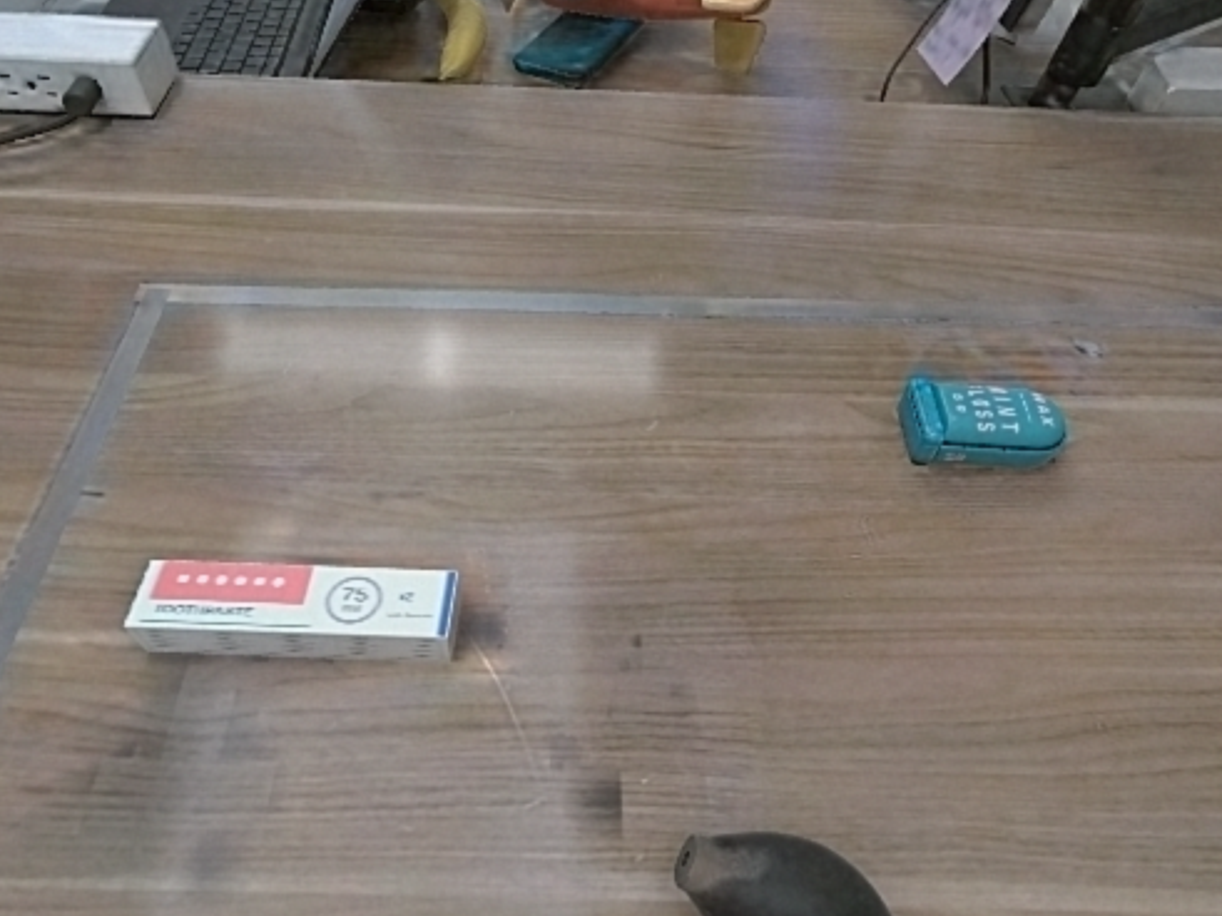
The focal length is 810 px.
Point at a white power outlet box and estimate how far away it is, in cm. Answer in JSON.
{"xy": [125, 65], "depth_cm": 61.2}
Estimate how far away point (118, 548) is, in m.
0.423
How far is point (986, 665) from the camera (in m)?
0.402
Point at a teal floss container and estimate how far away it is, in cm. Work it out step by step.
Location: (969, 409)
Endpoints: (940, 423), (1067, 431)
Span in the image = √((1067 - 940)² + (431 - 423)²) = 127 px
True span ≈ 7.2 cm
Depth = focal length × true span / span in the image = 810 × 7.2 / 127 = 45.9 cm
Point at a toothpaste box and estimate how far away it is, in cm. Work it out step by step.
Location: (180, 603)
Endpoints: (131, 604), (457, 617)
Span in the image = √((457 - 131)² + (617 - 604)²) = 326 px
True span ≈ 14.9 cm
Depth = focal length × true span / span in the image = 810 × 14.9 / 326 = 37.0 cm
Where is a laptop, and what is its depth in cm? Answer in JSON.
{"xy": [257, 8], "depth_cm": 81.2}
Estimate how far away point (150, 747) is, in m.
0.365
